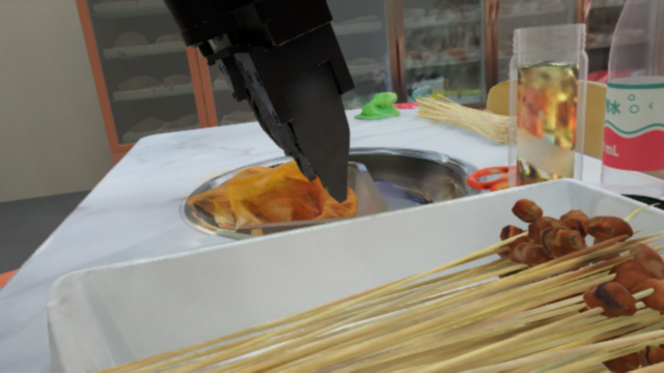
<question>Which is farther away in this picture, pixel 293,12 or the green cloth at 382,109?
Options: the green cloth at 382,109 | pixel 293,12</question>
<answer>the green cloth at 382,109</answer>
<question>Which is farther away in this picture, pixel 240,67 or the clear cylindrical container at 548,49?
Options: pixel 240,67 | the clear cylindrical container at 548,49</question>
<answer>the clear cylindrical container at 548,49</answer>
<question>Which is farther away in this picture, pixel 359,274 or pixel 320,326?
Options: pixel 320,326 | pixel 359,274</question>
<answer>pixel 359,274</answer>
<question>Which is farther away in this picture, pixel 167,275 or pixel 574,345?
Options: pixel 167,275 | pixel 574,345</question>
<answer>pixel 167,275</answer>
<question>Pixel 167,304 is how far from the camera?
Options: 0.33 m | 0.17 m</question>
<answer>0.33 m</answer>
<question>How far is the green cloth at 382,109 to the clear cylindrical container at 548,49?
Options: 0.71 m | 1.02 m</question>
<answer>0.71 m</answer>
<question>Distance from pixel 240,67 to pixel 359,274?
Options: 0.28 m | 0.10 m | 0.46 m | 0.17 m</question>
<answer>0.17 m</answer>
